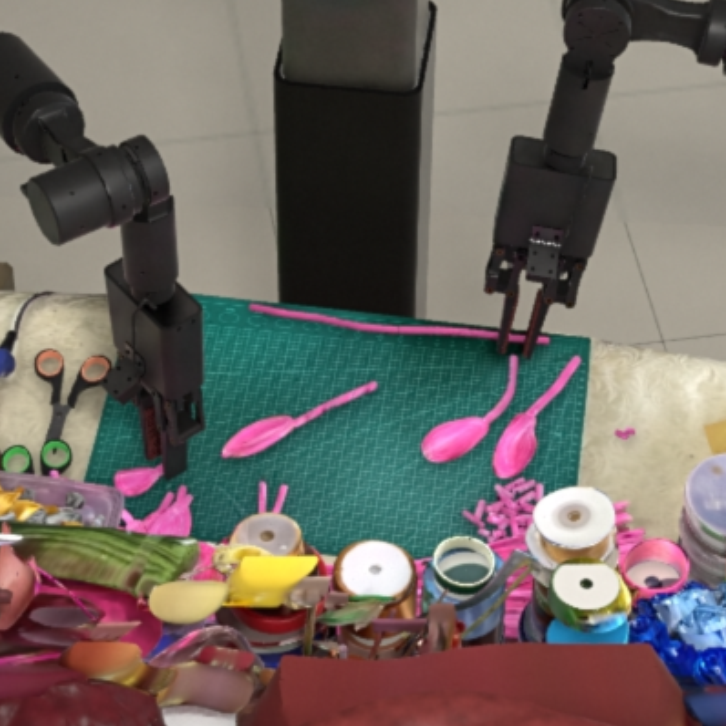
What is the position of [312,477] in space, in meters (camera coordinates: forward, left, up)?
(2.482, 0.046, -0.105)

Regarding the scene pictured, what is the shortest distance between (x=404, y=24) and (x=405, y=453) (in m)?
0.482

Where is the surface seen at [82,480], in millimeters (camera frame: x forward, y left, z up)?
(2481, 258, -108)

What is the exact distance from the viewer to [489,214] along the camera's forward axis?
12.318 ft

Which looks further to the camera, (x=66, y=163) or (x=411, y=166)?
(x=411, y=166)

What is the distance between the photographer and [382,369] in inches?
101.22

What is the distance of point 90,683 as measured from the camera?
203.5 centimetres

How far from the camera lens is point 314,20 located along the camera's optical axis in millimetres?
2735

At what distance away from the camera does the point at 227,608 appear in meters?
2.251

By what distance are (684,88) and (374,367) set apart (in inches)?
58.75

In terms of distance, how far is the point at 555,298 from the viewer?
247.1 centimetres

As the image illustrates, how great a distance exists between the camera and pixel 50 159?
88.02 inches

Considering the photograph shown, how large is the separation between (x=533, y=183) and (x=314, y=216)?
0.593 meters

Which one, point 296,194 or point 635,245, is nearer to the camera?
point 296,194

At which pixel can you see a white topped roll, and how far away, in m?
(400, 580), 2.193 m

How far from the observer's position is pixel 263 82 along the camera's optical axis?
3934 mm

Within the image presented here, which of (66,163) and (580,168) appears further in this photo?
(580,168)

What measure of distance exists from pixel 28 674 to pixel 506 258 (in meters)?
0.658
